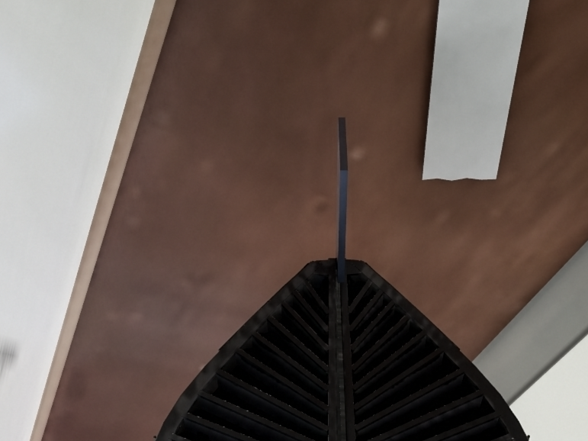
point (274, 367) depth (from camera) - 9.8 cm
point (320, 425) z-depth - 8.7 cm
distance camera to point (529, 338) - 14.4 cm
